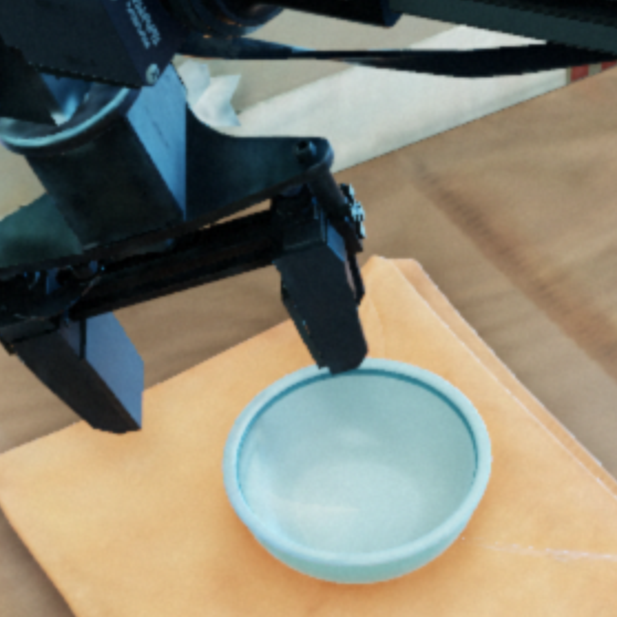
**Question:** Camera-wise, pixel [323, 180] or the grey green bowl at [293, 465], which is closer?
**Answer:** pixel [323, 180]

**Question:** Depth estimate for pixel [54, 67], please. Give it in centimeters. Number only.
**Answer:** 52.7

**Question:** If I'm looking through this camera, how far away is pixel [425, 494] in centimeters? Number only.
**Answer:** 71.2

